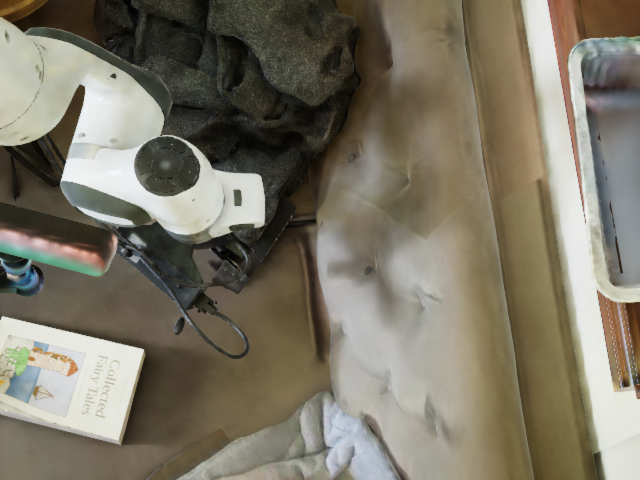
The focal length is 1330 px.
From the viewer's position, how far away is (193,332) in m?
1.814

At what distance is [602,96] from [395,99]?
1.499 ft

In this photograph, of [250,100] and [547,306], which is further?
[250,100]

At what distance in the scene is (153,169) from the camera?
1452 millimetres

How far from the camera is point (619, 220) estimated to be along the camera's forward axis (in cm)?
122.9

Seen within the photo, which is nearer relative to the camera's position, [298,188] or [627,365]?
[627,365]

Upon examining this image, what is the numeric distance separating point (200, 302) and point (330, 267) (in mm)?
271

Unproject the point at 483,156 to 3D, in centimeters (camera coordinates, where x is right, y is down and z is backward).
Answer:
(20.0, -10.2, -163.0)

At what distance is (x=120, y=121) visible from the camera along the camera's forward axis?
1508 millimetres

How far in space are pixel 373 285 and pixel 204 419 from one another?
0.954ft

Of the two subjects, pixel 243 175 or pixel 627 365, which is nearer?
pixel 627 365

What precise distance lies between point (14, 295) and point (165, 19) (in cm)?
42.6

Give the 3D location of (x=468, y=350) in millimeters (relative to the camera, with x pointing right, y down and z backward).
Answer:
(171, 127, -1533)

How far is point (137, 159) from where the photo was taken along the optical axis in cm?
145.6

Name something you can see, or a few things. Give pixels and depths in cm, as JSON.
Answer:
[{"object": "white book", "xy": [66, 370], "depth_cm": 175.6}]

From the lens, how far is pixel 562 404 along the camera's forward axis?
1548 millimetres

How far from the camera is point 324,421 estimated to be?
1.781 metres

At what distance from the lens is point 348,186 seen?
1.802 m
